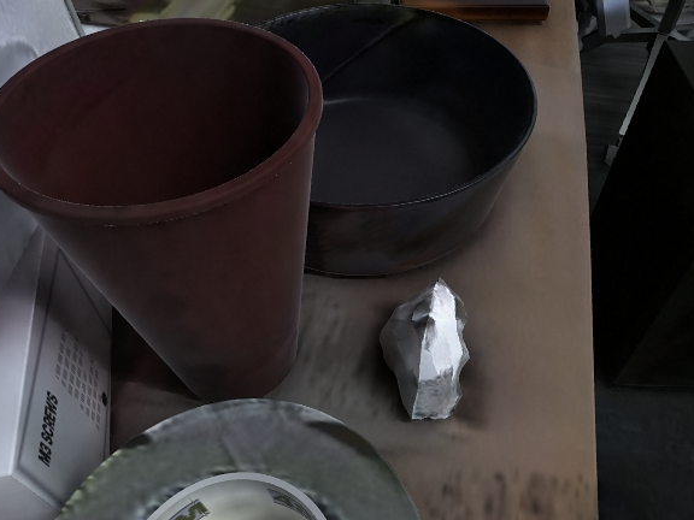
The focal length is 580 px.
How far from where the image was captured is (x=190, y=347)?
19.2 centimetres

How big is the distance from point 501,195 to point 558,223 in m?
0.035

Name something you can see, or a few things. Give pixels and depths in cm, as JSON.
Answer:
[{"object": "dark red cup", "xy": [156, 212], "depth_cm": 13.0}, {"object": "crumpled wrapper", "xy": [430, 391], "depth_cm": 22.3}]

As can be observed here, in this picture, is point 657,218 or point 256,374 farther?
point 657,218

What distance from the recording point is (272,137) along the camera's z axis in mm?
201

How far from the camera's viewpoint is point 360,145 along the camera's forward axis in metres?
0.345

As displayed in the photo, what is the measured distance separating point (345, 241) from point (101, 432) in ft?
0.405

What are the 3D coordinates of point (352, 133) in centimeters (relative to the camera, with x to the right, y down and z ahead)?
(0.4, -7.8, 35.3)

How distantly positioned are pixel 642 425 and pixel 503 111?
926 millimetres

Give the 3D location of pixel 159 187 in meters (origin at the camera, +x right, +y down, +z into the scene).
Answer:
(-0.070, -0.027, 0.219)

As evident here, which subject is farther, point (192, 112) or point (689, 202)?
point (689, 202)

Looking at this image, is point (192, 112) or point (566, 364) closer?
point (192, 112)

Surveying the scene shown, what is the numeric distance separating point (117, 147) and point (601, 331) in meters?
1.090

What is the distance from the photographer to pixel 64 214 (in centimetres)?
13.1

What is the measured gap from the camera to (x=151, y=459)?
182 millimetres

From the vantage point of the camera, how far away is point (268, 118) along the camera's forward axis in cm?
19.8

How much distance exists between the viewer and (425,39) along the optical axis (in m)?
0.339

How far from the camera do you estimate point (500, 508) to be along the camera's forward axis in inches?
8.40
